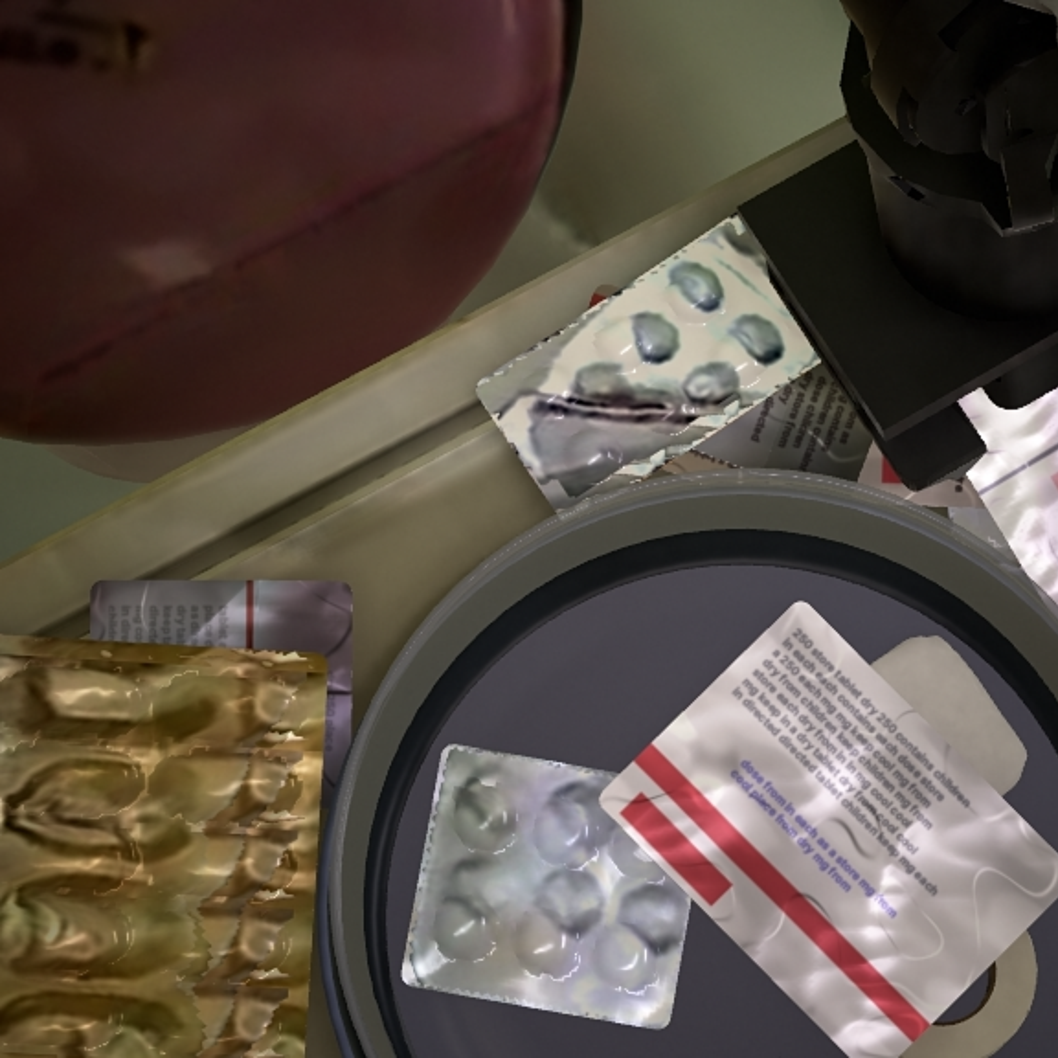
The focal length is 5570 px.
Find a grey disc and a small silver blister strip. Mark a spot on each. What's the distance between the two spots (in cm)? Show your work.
Grey disc: at (493, 649), depth ~ 132.0 cm
Small silver blister strip: at (540, 891), depth ~ 130.9 cm
Offset across the image ~ 5.8 cm
Depth offset = 132.0 - 130.9 = 1.1 cm
Total distance = sqrt(offset across the image**2 + depth offset**2) = sqrt(5.8**2 + 1.1**2) = 5.9 cm
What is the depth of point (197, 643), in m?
1.32
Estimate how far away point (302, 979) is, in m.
1.31
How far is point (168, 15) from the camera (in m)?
1.85
